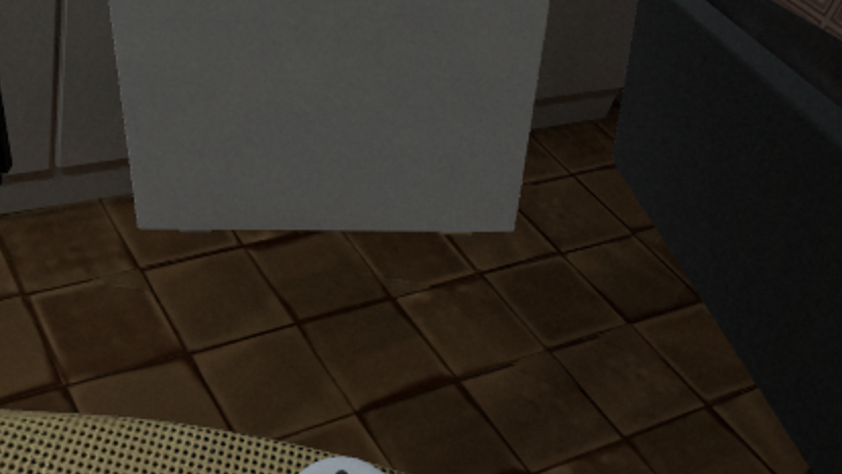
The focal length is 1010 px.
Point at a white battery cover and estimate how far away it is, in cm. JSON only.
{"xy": [279, 11], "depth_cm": 12.5}
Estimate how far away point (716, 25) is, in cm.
8.4
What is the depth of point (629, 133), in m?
0.103
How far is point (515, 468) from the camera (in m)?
1.554
